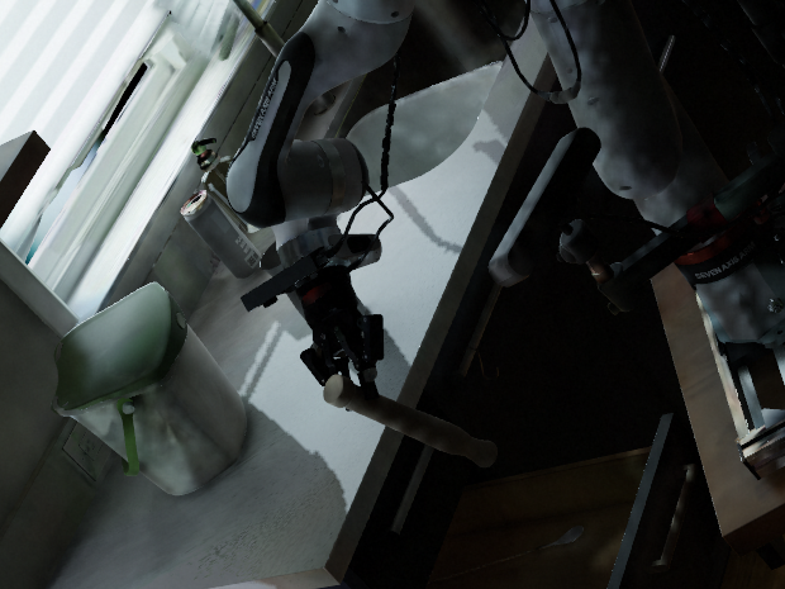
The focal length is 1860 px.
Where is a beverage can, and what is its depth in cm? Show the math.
Position in the image: (239, 262)
Edge pixels: (190, 198), (253, 272)
Apparent size = sqrt((253 - 190)^2 + (272 - 198)^2) = 97 px
Real size: about 16.2 cm
Distance from the camera = focal length * real size / apparent size = 1860 * 16.2 / 97 = 310.6 cm
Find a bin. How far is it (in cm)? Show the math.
Position in the image: (156, 431)
Edge pixels: (88, 318), (202, 486)
Apparent size = sqrt((202 - 88)^2 + (486 - 318)^2) = 203 px
Real size: about 31.9 cm
Distance from the camera = focal length * real size / apparent size = 1860 * 31.9 / 203 = 292.3 cm
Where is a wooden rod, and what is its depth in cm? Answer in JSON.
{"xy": [381, 412], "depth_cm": 240.4}
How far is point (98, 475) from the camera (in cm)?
297.9
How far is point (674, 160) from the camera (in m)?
2.161
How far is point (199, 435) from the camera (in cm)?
269.3
